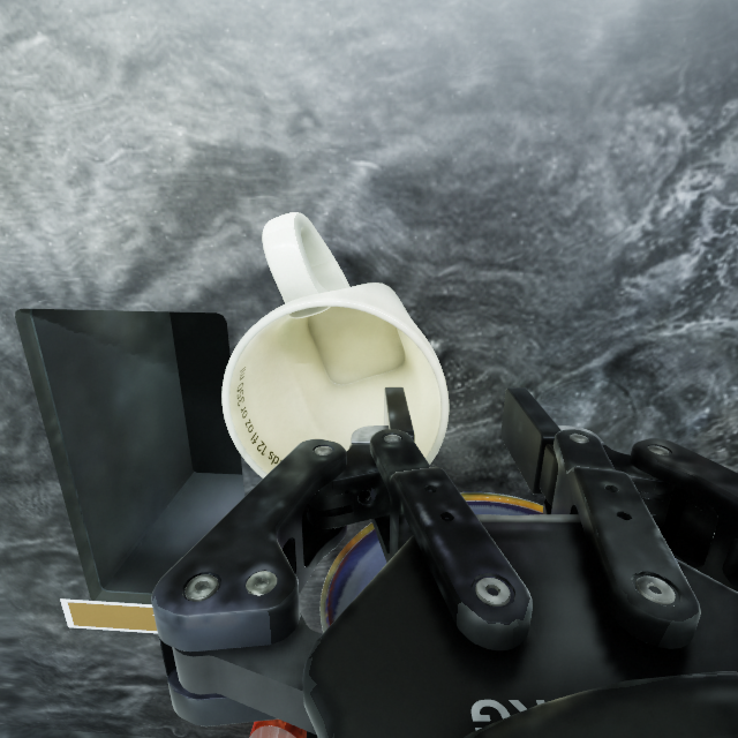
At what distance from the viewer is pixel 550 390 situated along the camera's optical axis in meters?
0.290

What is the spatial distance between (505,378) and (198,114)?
9.34 inches

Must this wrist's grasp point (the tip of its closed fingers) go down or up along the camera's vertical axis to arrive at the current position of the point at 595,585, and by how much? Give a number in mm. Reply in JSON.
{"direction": "down", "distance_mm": 23}

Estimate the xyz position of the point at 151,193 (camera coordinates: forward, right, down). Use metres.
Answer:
(0.265, -0.128, -0.103)

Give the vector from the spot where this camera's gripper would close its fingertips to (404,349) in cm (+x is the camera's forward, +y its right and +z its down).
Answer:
(10.9, -1.0, -2.8)

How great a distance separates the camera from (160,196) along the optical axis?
0.265m

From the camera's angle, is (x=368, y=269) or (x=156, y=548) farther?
(x=156, y=548)

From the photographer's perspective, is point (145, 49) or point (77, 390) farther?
point (77, 390)

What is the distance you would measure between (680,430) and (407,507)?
0.282m

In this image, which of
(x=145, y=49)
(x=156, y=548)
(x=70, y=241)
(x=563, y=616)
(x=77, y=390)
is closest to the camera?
(x=563, y=616)

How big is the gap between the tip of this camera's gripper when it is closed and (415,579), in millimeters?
95

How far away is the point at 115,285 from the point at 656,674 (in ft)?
1.031

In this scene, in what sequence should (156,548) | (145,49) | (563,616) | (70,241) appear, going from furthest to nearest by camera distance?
(156,548)
(70,241)
(145,49)
(563,616)

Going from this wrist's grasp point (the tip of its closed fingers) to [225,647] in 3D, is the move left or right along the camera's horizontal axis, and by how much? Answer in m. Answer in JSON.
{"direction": "left", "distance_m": 0.055}

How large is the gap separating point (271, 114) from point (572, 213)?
0.577 feet

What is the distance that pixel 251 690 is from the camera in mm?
73

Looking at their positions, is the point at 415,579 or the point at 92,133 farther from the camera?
the point at 92,133

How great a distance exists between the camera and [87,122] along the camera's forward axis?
254 millimetres

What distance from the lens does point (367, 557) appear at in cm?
33.2

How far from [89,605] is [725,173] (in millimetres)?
547

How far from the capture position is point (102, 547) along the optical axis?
39.3 centimetres

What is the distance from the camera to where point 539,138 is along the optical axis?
0.242 m

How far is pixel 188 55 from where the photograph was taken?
0.239 meters

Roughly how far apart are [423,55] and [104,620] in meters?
0.484

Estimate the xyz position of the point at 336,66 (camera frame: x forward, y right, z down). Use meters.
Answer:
(0.237, -0.017, -0.159)

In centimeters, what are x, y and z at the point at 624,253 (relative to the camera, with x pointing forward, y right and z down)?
(25.9, 14.7, -6.7)

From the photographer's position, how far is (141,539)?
452mm
